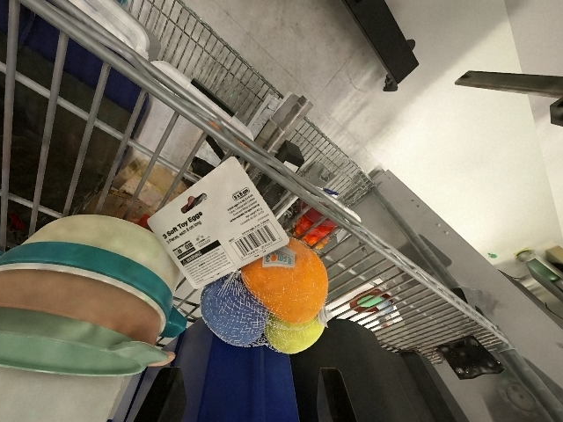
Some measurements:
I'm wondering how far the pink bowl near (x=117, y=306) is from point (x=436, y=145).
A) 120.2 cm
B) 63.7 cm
A) 120.2 cm
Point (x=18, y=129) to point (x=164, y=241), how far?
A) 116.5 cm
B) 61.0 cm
B) 61.0 cm
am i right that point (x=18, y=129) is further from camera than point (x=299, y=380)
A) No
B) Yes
B) Yes
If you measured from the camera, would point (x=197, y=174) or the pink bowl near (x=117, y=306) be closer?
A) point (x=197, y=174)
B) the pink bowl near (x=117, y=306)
B) the pink bowl near (x=117, y=306)
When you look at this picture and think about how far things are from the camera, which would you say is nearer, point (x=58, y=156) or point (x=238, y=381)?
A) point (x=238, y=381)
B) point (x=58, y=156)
A) point (x=238, y=381)
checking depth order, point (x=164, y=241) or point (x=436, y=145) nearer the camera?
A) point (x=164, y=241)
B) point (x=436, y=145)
A) point (x=164, y=241)
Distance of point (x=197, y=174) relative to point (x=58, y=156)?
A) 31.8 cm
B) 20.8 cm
A) 31.8 cm
